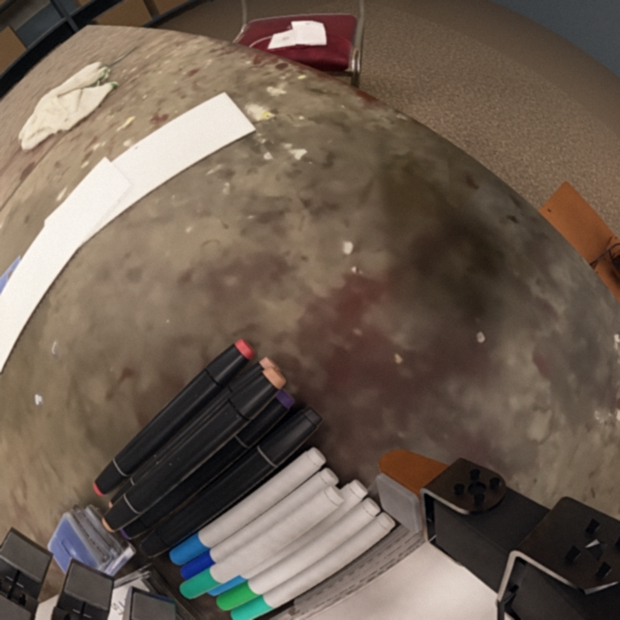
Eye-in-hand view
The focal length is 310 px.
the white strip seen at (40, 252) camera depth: 23.4 centimeters.
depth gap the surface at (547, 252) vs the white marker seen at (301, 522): 4.5 centimeters.
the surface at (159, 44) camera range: 35.6 centimeters.
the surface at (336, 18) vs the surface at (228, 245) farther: The surface at (336, 18).
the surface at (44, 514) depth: 16.0 centimeters.
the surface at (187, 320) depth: 19.2 centimeters.
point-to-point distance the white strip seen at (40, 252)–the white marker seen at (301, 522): 34.2 centimeters.
